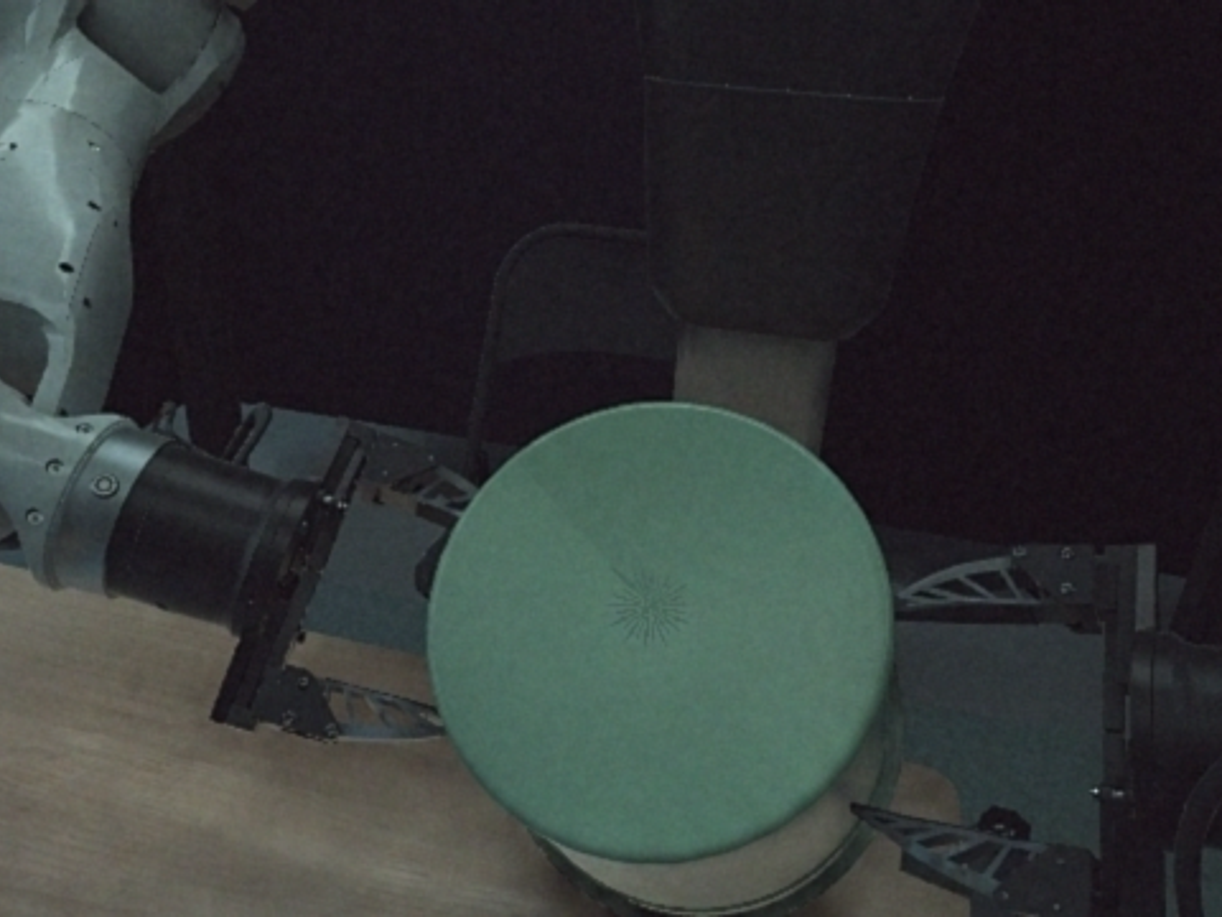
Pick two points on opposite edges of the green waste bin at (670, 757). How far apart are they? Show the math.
Actual size ~ 16.1 cm
Edges: (428, 659), (892, 659)
Apparent size = 892 - 428 = 464 px
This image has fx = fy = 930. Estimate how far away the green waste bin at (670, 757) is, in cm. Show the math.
Distance = focal length * actual size / apparent size = 930 * 16.1 / 464 = 32.3 cm
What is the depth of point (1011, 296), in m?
1.602
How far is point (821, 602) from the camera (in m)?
0.320
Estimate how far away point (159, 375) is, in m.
1.996
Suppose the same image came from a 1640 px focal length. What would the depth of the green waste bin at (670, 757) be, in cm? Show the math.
Distance = focal length * actual size / apparent size = 1640 * 16.1 / 464 = 56.9 cm
